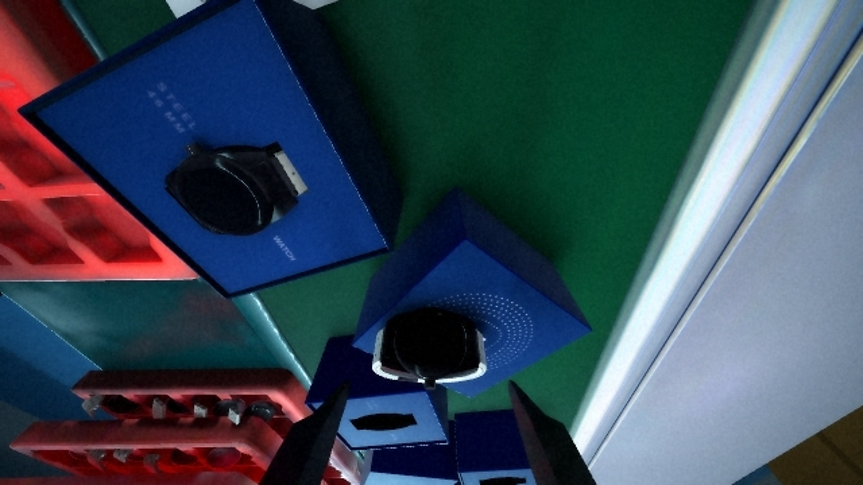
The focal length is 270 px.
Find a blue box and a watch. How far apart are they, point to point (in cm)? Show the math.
Blue box: pixel (247, 57), depth ≈ 10.4 cm
Watch: pixel (414, 352), depth ≈ 15.1 cm
Difference across the image ≈ 14.9 cm
Depth difference = 15.1 - 10.4 = 4.7 cm
Total distance = √(difference across the image² + depth difference²) = √(14.9² + 4.7²) = 15.6 cm
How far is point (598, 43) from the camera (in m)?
0.16
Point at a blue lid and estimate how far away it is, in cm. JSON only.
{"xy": [499, 262], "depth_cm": 15.5}
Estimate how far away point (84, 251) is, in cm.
21.6
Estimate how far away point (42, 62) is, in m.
0.14
